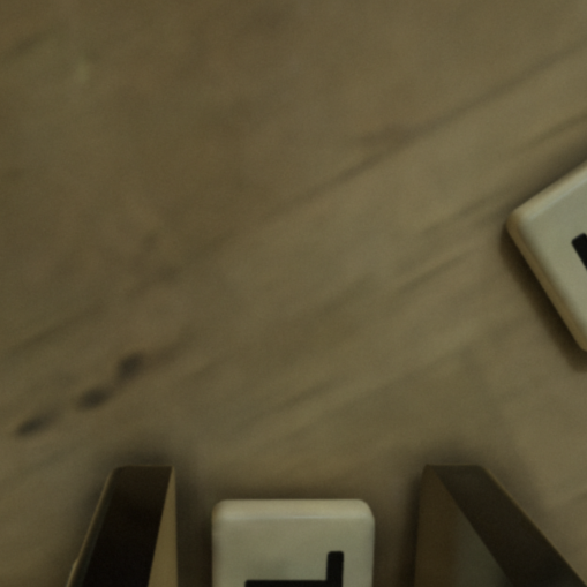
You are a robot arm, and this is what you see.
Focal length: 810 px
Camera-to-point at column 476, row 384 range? It's about 9.5cm away.
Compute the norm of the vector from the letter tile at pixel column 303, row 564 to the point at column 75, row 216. It's about 4.7cm.
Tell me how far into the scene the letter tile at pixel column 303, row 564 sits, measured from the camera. That's 9.1cm.
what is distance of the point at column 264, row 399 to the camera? Depth: 9.3cm.
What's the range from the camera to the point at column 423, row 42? The camera is 8.9cm from the point at column 423, row 42.
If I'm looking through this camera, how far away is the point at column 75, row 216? Roughly 8.9cm.
